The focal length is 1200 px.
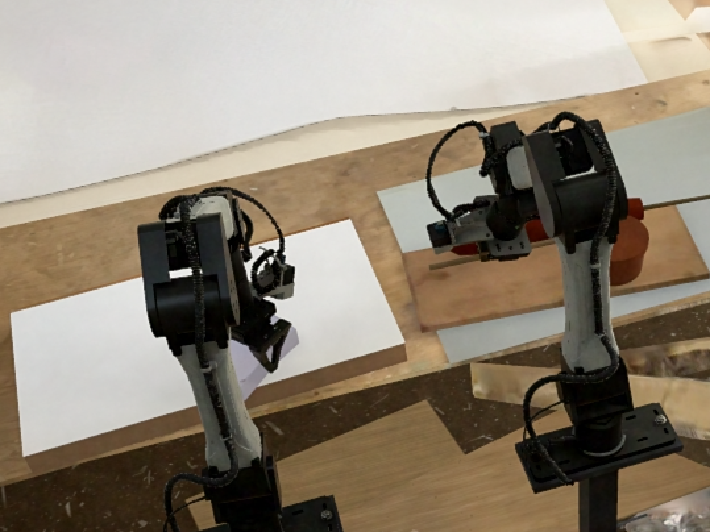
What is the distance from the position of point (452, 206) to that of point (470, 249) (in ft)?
0.54

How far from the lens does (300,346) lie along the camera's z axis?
174.4 centimetres

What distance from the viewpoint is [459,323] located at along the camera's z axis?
1777 millimetres

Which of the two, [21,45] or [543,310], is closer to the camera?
[543,310]

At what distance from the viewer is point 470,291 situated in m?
1.82

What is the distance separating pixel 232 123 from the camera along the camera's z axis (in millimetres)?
2424

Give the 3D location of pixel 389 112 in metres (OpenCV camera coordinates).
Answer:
(0.068, -0.301, 2.368)

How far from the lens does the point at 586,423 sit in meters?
1.51

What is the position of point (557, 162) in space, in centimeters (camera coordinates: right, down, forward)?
(23.1, -11.8, 135.8)

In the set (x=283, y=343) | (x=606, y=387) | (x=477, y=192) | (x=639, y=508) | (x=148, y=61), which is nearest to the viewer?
(x=606, y=387)

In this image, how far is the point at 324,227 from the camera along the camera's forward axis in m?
1.94

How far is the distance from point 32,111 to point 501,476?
1.23 meters

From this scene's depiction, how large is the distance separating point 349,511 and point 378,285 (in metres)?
0.72

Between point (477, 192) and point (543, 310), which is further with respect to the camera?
point (477, 192)

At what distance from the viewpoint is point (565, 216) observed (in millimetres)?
1341

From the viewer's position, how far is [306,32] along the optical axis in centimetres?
264.7

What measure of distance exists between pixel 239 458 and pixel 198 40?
1.47 meters

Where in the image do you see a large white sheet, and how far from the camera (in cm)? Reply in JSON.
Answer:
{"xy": [7, 108], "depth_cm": 258.3}
